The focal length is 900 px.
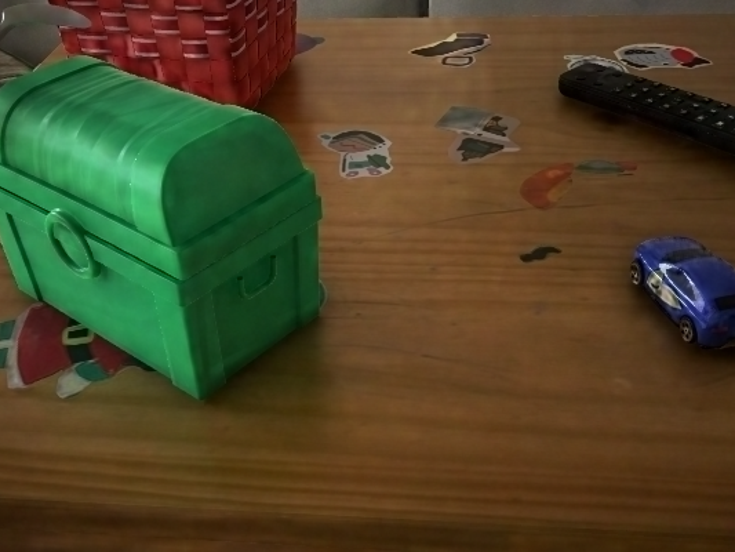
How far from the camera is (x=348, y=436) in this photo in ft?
1.108

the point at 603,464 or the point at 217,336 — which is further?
the point at 217,336

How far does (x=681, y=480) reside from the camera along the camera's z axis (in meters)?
0.314

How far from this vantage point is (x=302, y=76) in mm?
624

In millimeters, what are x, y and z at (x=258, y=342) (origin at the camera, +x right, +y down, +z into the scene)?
(-45, 28, 373)

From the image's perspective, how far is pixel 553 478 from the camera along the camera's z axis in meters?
0.318

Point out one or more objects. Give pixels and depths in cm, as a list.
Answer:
- black remote (708, 115): 51.5 cm
- green box container (105, 228): 33.7 cm

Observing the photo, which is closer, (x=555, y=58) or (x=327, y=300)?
(x=327, y=300)

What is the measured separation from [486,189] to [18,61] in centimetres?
137.5

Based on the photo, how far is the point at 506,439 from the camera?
0.334 metres

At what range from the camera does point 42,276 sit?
1.319ft

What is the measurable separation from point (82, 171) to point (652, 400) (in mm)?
234

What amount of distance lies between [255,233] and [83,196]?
0.068 metres

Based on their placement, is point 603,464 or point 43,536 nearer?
point 603,464

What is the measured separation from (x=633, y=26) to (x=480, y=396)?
42.6 centimetres

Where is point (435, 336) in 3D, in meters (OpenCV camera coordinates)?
(0.029, 0.026, 0.385)

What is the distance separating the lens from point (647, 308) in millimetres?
395

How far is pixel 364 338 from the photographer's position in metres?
0.385
